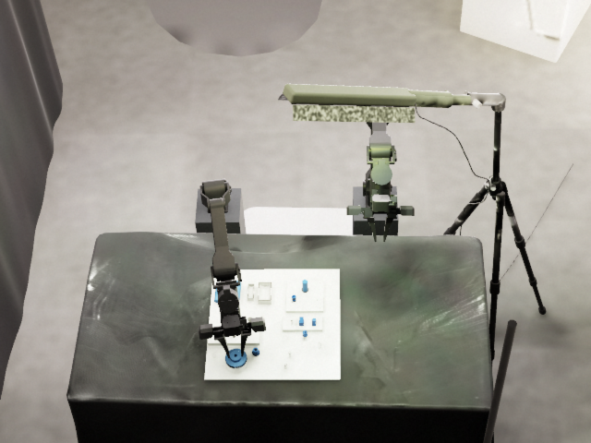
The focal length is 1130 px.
[INFO] the spot at (68, 440) depth from viewpoint: 3.9 metres
[INFO] distance from camera to the light stand at (502, 198): 3.4 metres
[INFO] the spot at (457, 198) camera depth: 4.5 metres
[INFO] z offset the spot at (123, 156) from the spot at (101, 357): 1.5 metres
[INFO] the spot at (367, 94) z-depth: 2.8 metres
[INFO] distance from camera to the spot at (440, 219): 4.5 metres
[INFO] the spot at (547, 315) camera range: 4.2 metres
